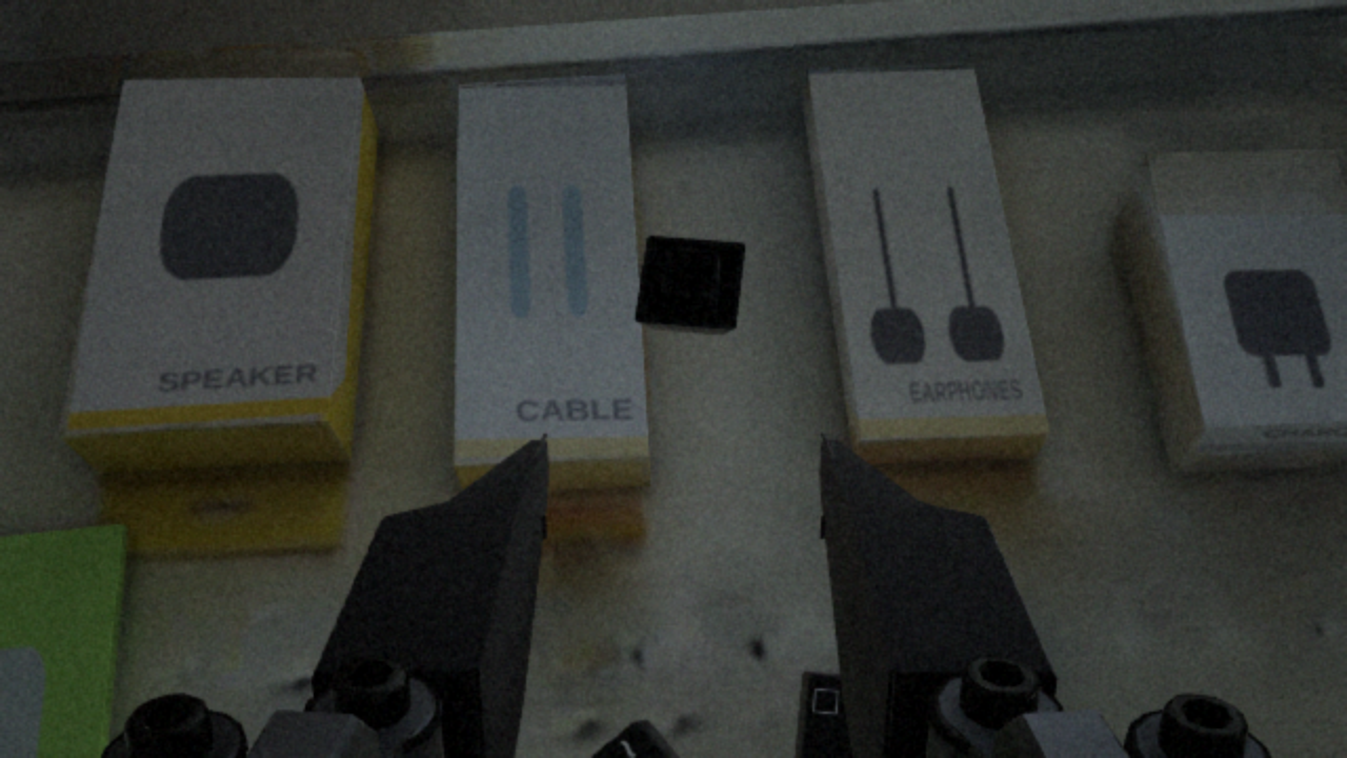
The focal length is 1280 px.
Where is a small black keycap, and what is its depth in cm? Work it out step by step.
Location: (672, 278)
Opposite edges: (640, 280), (740, 290)
Apparent size = √((740 - 640)² + (290 - 280)²) = 100 px
True size ≈ 1.8 cm
Depth = focal length × true size / apparent size = 1280 × 1.8 / 100 = 23.0 cm
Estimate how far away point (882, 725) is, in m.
0.100
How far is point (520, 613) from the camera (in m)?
0.125
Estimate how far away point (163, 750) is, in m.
0.083
